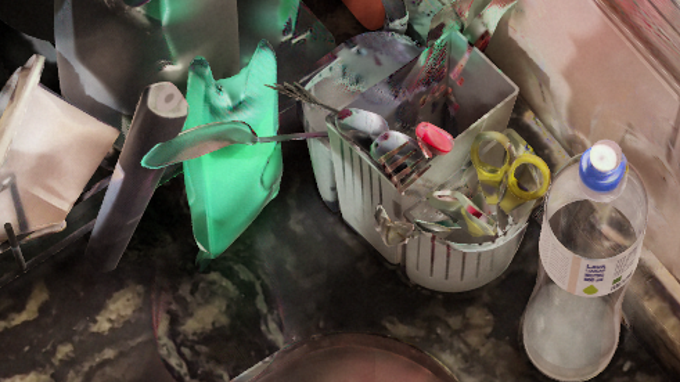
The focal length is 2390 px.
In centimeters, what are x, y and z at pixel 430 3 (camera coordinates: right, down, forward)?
(5.9, -12.3, 156.4)

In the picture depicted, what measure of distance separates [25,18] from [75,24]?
0.135 m

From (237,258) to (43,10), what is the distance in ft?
0.685

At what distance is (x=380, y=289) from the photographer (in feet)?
4.973

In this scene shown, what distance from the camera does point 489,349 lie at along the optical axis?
149.5 cm

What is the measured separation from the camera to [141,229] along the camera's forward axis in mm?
1537

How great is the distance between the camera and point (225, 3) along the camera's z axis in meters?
1.425

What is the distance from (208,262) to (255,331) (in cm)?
5.7

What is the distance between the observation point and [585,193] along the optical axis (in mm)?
1314

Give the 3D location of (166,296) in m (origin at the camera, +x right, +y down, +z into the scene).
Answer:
(-0.109, 0.067, 1.513)

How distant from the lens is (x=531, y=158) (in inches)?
56.17

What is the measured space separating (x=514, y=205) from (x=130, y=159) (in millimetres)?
241

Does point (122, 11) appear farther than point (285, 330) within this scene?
No

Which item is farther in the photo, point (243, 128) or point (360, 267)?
point (360, 267)

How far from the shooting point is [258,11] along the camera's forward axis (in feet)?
5.250

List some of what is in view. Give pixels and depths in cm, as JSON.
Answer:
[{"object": "clear bottle", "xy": [592, 289], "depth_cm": 136.7}, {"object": "metal spoon", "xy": [197, 139], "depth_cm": 140.5}]

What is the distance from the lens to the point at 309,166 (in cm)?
156.1
